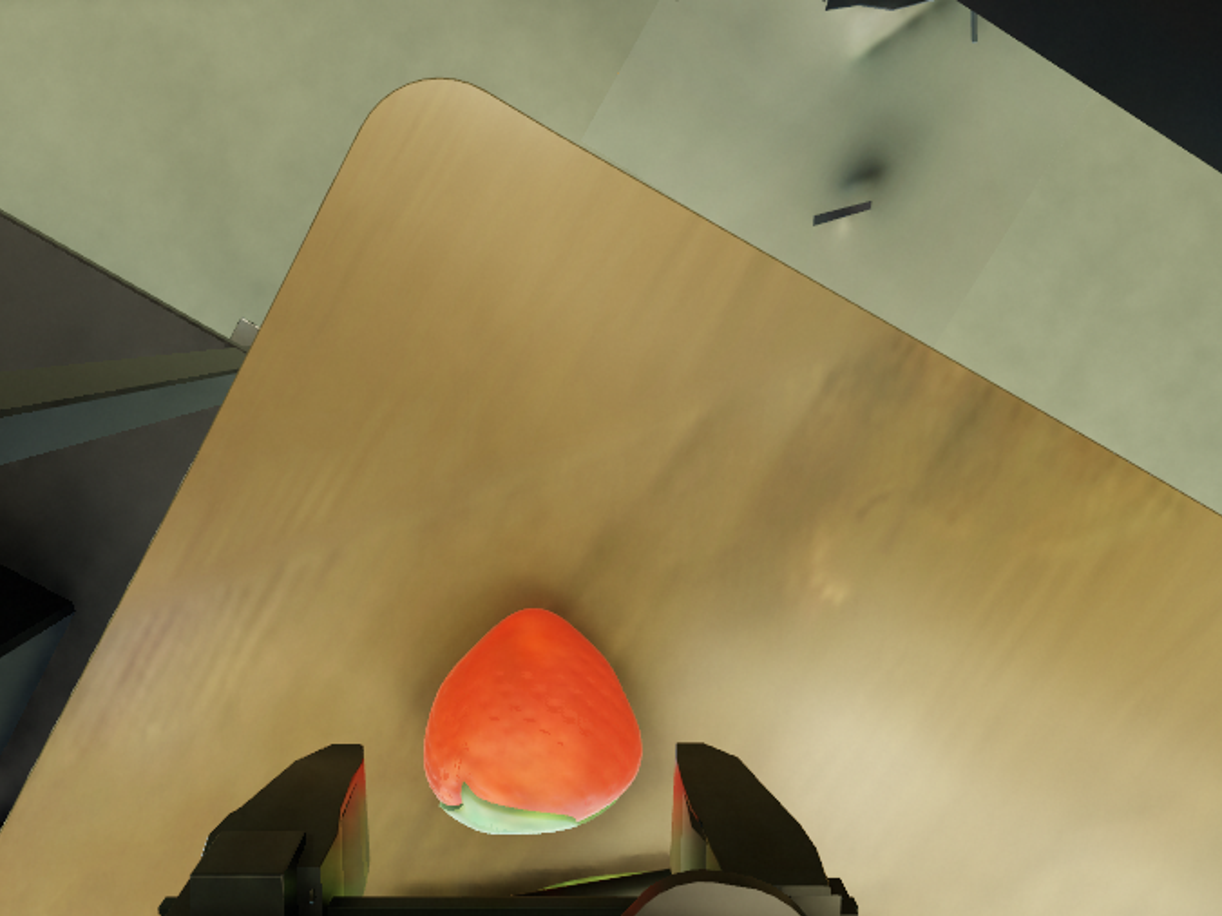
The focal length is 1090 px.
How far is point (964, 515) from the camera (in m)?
0.238
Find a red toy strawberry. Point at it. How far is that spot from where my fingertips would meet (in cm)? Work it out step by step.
Where the fingertips would meet: at (523, 812), depth: about 19.4 cm
Red toy strawberry: at (558, 714), depth: about 21.3 cm
Ahead = object depth - fingertip depth = 21.3 - 19.4 = 1.9 cm
Right of the fingertips: about 0.6 cm
Down from the fingertips: about -1.4 cm
Distance = sqrt(ahead^2 + right^2 + down^2) = sqrt(1.9^2 + 0.6^2 + (-1.4)^2) = 2.4 cm
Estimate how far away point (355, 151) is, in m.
0.223
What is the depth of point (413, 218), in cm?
22.5
